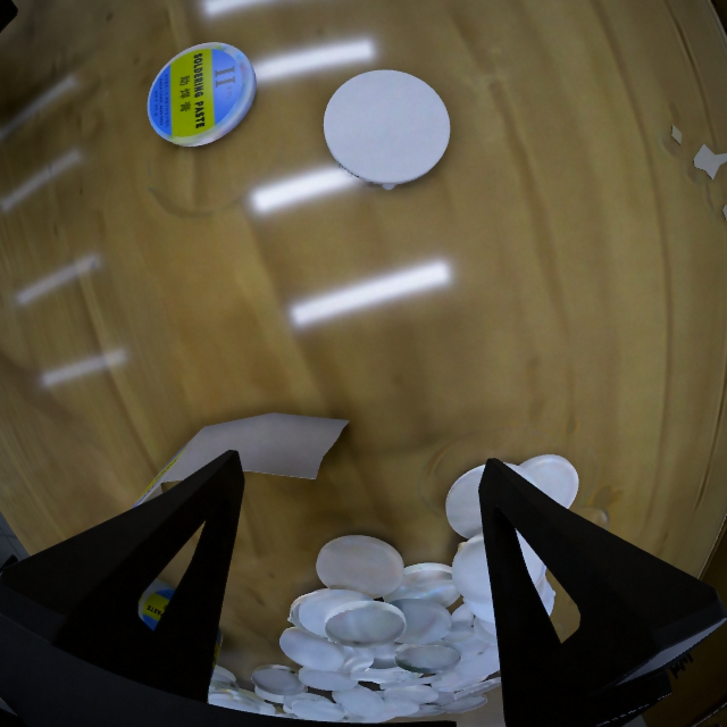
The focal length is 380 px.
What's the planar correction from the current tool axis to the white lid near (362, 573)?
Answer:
0.1 centimeters to the left, 13.2 centimeters down
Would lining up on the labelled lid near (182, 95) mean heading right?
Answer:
Nope
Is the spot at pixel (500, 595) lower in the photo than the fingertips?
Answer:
Yep
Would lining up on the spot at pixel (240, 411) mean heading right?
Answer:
Nope
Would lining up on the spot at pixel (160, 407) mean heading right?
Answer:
Nope
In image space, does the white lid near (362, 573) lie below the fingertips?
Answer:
Yep
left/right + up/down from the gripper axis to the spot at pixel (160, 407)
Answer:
11.0 centimeters to the left, 2.8 centimeters down
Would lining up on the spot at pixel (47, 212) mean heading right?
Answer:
Nope
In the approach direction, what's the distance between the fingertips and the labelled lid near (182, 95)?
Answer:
9.1 centimeters
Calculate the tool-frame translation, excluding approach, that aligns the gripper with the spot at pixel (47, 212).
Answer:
17.9 centimeters to the left, 8.5 centimeters up
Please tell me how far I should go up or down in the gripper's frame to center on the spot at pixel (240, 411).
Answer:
2.9 centimeters down
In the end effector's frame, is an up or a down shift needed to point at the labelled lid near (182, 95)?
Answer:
Up
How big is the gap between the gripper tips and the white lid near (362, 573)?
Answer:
13.8 centimeters
